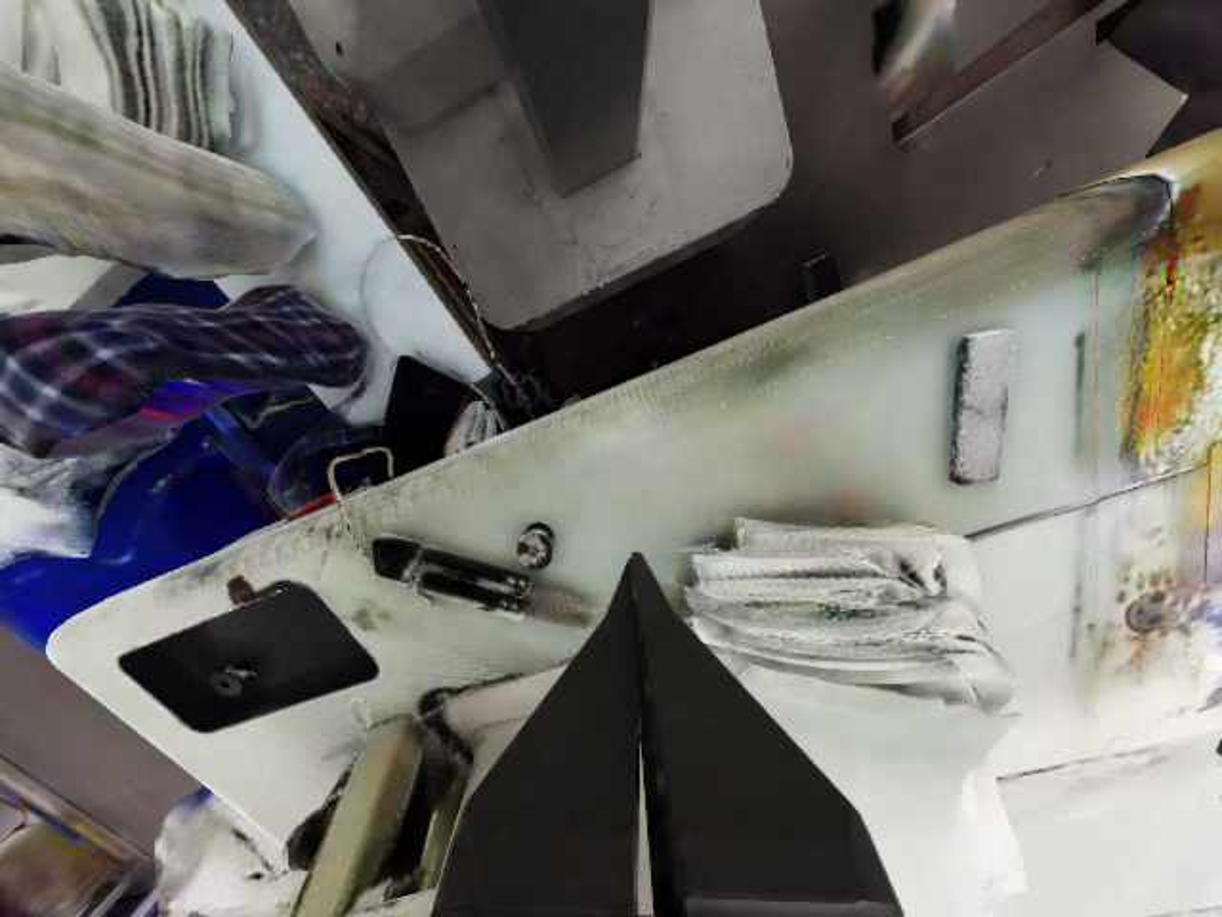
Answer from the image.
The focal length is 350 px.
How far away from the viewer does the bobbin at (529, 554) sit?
152 millimeters
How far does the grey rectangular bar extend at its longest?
58 millimeters
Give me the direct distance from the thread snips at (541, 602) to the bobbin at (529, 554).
29 millimeters
